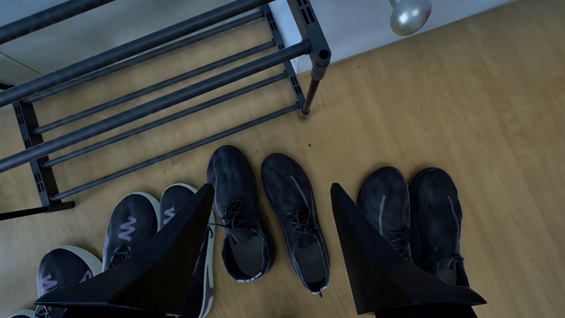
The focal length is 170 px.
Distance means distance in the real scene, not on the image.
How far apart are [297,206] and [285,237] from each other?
0.248 feet

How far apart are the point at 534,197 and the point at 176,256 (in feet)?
2.26

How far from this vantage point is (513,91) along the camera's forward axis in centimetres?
40.3

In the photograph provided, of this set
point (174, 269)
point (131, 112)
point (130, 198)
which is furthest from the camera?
point (130, 198)

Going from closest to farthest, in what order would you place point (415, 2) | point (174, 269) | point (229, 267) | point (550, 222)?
point (174, 269)
point (415, 2)
point (229, 267)
point (550, 222)

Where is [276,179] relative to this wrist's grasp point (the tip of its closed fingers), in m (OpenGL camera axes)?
(-0.004, -0.020, -0.221)

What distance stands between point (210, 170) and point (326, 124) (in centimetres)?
27.2

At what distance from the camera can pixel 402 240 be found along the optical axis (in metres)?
0.32

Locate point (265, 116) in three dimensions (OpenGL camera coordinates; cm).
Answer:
(-3.6, 8.9, -36.5)

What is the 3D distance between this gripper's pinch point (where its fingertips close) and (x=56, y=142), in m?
0.25

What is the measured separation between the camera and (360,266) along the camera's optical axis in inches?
3.62

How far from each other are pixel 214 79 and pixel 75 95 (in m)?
0.47

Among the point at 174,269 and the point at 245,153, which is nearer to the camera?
the point at 174,269

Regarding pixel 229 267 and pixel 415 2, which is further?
pixel 229 267

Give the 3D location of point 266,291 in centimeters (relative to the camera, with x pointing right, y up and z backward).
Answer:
(-3.4, -29.1, -38.2)

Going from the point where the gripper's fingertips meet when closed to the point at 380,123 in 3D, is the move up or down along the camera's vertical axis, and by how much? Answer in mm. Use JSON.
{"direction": "up", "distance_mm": 102}

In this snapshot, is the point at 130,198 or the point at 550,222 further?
the point at 550,222

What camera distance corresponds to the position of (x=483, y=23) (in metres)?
0.41

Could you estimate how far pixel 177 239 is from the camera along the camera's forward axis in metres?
0.09

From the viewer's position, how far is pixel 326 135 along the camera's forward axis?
40.0 centimetres

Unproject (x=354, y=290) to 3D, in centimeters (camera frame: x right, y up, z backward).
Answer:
(4.2, -7.6, -10.1)

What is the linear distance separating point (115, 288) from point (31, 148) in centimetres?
25.2

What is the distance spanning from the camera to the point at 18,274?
386mm

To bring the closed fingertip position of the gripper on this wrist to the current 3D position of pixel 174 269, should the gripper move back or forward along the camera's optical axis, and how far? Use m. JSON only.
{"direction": "back", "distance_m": 0.039}

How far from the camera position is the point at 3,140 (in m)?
0.40

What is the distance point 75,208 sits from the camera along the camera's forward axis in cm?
39.3

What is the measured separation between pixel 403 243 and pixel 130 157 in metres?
0.60
